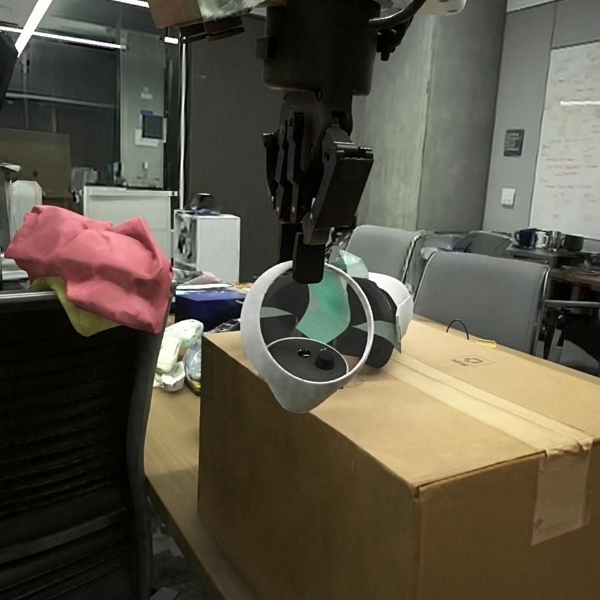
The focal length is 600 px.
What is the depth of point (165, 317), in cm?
80.6
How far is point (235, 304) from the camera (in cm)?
188.3
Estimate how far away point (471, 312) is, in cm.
211.6
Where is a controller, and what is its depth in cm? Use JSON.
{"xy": [301, 389], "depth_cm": 41.1}
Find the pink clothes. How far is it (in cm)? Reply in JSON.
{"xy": [130, 283], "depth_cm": 65.7}
